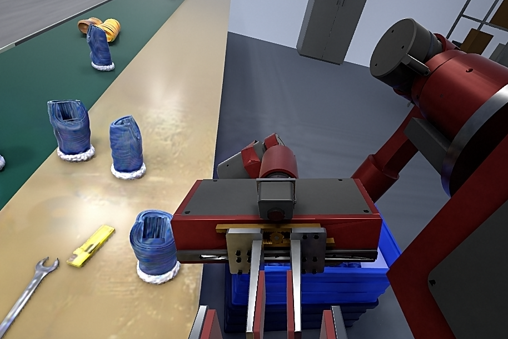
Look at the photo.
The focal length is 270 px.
- How close are the fingertips to the spot at (298, 285), distance-wise? Reply in plain English.
- Straight-line range from the fingertips to the spot at (298, 285): 47mm.
- What's the approach distance from the fingertips to the spot at (486, 109)? Reply in plain English.
- The axial distance from the jaws to the spot at (486, 109) is 162mm.
- Give me the side offset to the spot at (486, 109), measured from the fingertips. Reply in plain English.
- Seen from the wrist camera, the spot at (486, 109) is offset from the fingertips by 174mm right.
